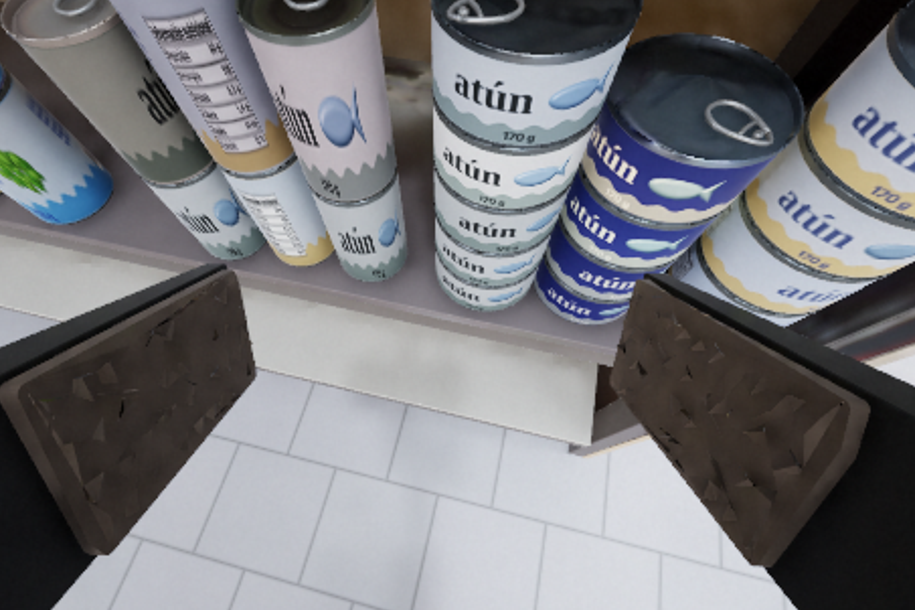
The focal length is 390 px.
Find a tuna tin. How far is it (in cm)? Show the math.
Pixel: (541, 45)
Opposite edges: (431, 47), (625, 47)
Size in the image = 625 - 431 = 194 px
Physical size: about 7.5 cm
Depth = focal length * physical size / size in the image = 390 * 7.5 / 194 = 15.1 cm
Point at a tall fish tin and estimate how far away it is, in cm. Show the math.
Pixel: (324, 118)
Opposite edges: (273, 100), (382, 54)
Size in the image = sqrt((382 - 273)^2 + (100 - 54)^2) = 118 px
Physical size: about 5.7 cm
Depth = focal length * physical size / size in the image = 390 * 5.7 / 118 = 18.8 cm
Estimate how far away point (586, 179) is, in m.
0.209
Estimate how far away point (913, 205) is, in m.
0.149
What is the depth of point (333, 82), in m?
0.173
